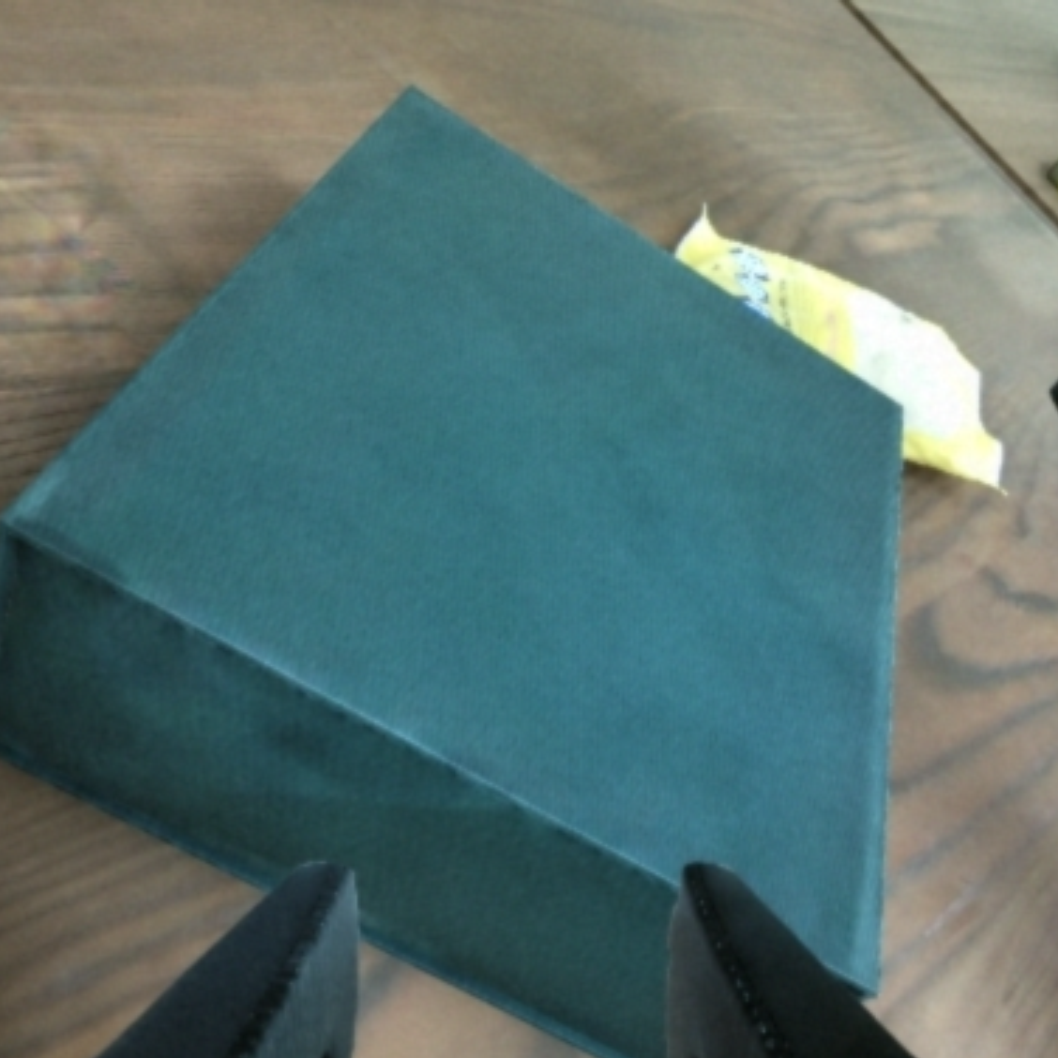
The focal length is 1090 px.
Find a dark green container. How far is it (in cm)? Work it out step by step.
Position in the image: (482, 412)
Edges: (126, 382), (888, 763)
Apparent size = sqrt((888 - 126)^2 + (763 - 382)^2) = 852 px
True size ≈ 18.2 cm
Depth = focal length * true size / apparent size = 1090 * 18.2 / 852 = 23.3 cm
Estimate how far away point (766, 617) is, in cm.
25.8
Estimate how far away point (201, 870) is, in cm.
24.6
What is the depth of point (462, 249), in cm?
28.6
